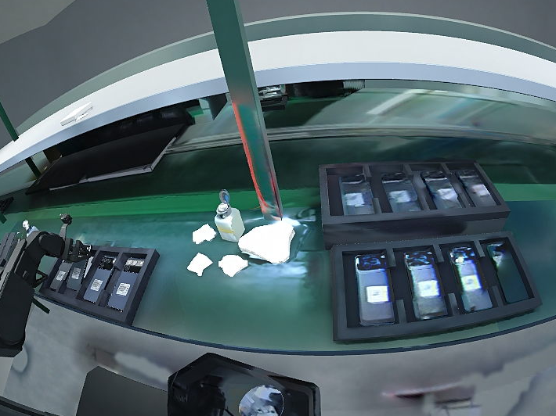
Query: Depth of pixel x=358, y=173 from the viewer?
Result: around 68.6 centimetres
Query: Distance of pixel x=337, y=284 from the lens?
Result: around 50.7 centimetres
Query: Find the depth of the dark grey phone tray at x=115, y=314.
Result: around 52.2 centimetres
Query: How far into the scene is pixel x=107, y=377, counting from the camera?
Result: around 84.5 centimetres
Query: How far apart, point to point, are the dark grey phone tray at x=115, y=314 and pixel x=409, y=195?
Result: around 78.2 centimetres
